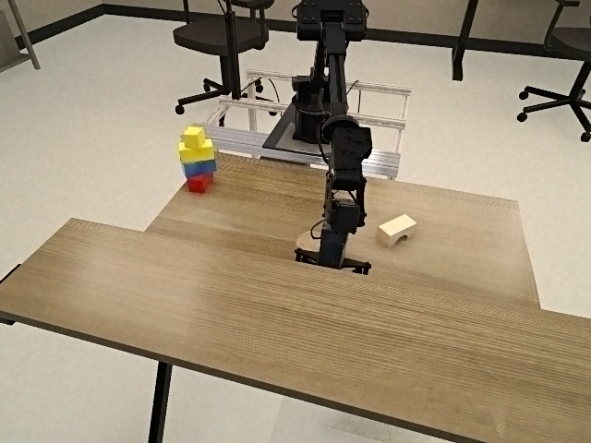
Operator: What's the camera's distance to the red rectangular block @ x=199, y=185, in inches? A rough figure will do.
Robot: 31 inches
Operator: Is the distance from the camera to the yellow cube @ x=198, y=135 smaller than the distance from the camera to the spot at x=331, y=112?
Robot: no
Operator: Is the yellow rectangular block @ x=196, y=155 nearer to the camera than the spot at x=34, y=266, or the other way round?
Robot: the spot at x=34, y=266
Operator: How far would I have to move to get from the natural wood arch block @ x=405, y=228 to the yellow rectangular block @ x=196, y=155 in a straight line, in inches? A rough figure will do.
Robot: 16 inches
